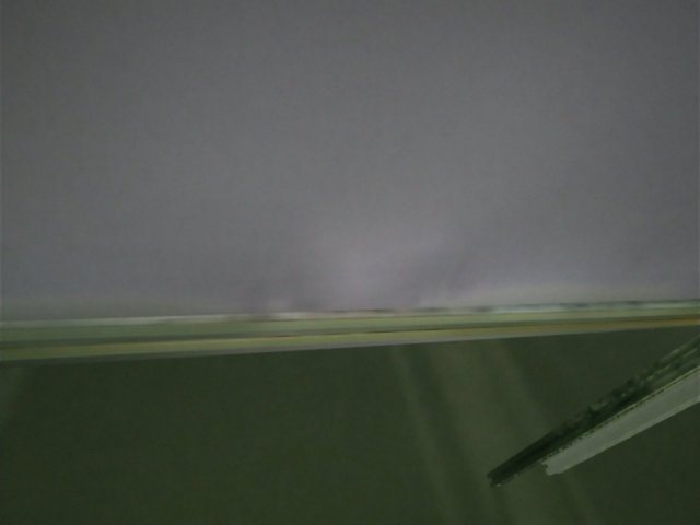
(1) Which is at a greater distance from the camera, the spot at pixel (618, 319) or the spot at pixel (528, 111)?
Solution: spot at pixel (618, 319)
(2) Which is at a greater distance from the camera, the spot at pixel (446, 219) or the spot at pixel (398, 148)?
Solution: spot at pixel (446, 219)
(3) Which is at a greater distance from the camera, the spot at pixel (244, 300) or the spot at pixel (360, 16)?
Solution: spot at pixel (244, 300)
(4) the depth at the spot at pixel (413, 163), in centimeters? No need to be exact. Just the number.
Solution: 17
(5) Determine the distance from the spot at pixel (528, 111) to the spot at pixel (413, 163). [centimeters] No need to be exact. Just the number.
Solution: 5
